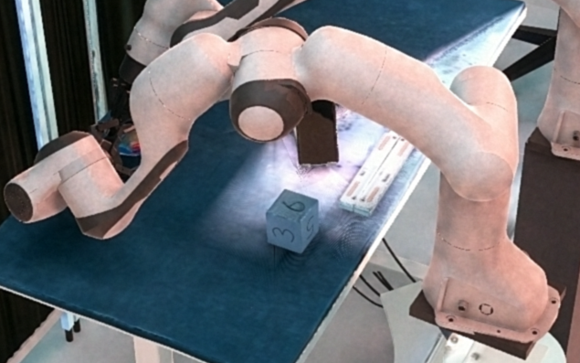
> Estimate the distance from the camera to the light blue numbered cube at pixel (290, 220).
Looking through the camera, the light blue numbered cube at pixel (290, 220) is about 2.48 meters away.
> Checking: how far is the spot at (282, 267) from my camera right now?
The spot at (282, 267) is at a depth of 2.49 meters.
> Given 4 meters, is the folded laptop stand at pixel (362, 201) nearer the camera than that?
yes
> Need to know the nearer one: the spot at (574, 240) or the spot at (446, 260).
Depth-wise, of the spot at (574, 240) and the spot at (446, 260), the nearer is the spot at (446, 260).
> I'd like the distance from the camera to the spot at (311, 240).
The image puts the spot at (311, 240) at a depth of 2.54 meters.
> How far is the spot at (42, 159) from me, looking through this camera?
Looking through the camera, the spot at (42, 159) is about 2.37 meters away.
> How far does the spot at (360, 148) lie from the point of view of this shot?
The depth of the spot at (360, 148) is 2.74 meters.
